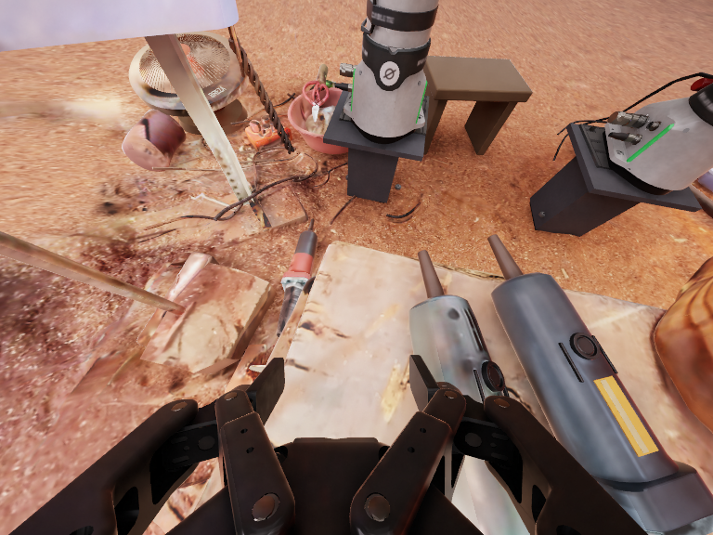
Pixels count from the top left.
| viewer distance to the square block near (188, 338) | 414 mm |
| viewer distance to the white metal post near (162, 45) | 330 mm |
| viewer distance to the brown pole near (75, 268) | 252 mm |
